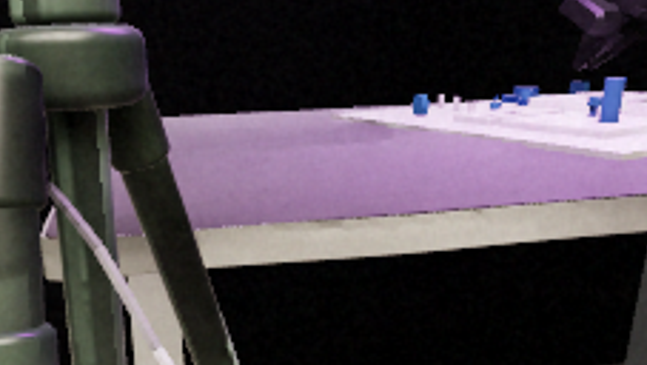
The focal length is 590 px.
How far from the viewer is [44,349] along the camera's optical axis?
0.154 m

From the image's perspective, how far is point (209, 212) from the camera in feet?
1.100

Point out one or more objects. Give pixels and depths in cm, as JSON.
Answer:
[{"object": "white task board", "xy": [634, 135], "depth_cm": 59.5}]

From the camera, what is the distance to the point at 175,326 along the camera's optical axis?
0.576 metres

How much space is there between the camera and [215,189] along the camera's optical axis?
0.385m

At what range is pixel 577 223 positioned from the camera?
1.285 feet

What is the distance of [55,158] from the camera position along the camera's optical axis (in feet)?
0.637

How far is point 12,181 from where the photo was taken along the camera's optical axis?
15.3cm

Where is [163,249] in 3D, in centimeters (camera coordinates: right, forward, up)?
(-7.3, 25.4, -3.0)

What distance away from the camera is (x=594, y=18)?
815 millimetres

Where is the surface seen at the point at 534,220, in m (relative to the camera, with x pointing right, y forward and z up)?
(0.121, 0.381, -0.025)
